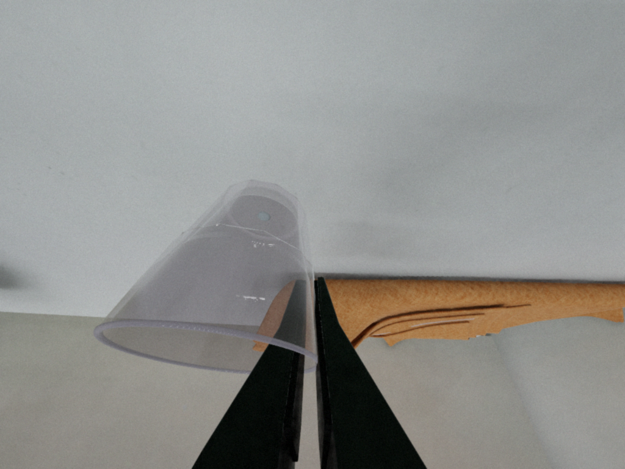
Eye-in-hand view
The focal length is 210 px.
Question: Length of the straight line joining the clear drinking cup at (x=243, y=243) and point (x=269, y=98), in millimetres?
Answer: 87 mm.

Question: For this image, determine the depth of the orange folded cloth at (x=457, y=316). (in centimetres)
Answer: 28.0 cm.

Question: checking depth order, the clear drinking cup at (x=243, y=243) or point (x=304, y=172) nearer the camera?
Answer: The clear drinking cup at (x=243, y=243).

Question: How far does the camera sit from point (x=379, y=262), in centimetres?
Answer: 24.4 cm.

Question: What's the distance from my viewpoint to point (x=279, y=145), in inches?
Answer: 5.4 in.

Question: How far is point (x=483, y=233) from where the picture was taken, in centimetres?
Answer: 20.0 cm.

